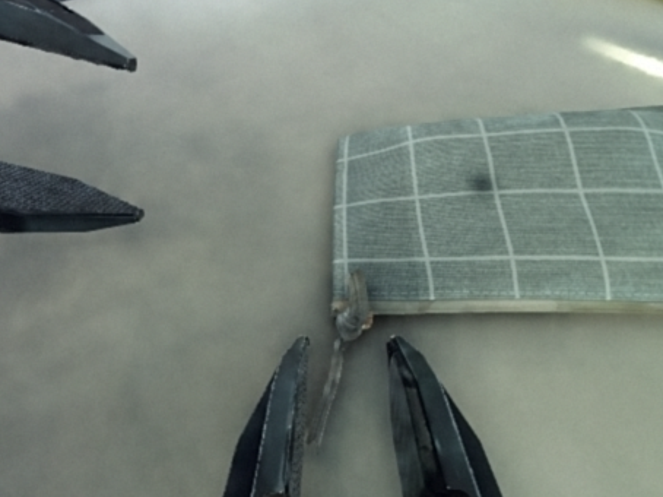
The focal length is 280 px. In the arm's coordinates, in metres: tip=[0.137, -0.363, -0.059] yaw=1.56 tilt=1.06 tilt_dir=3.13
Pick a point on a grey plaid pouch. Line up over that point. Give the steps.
Grey plaid pouch: pixel (595, 214)
Spot straight below the gripper: (345, 350)
Gap right in the picture ≈ 0.121 m
Gap up in the picture ≈ 0.059 m
Picture right, in the arm's axes = (cos(yaw), sin(yaw)) = (cos(1.56), sin(1.56)) = (0.011, 1.000)
Picture up, in the arm's axes = (-sin(yaw), cos(yaw)) = (-1.000, 0.011)
Move = gap right * picture right + gap up * picture up = 0.121 * (0.011, 1.000) + 0.059 * (-1.000, 0.011) = (-0.058, 0.122) m
New position = tip + move = (0.137, -0.363) + (-0.058, 0.122) = (0.079, -0.241) m
Length of the move = sqrt((-0.058)^2 + 0.122^2) = 0.135 m
Lined up already (within 0.02 m)? 0.135 >= 0.02, so no
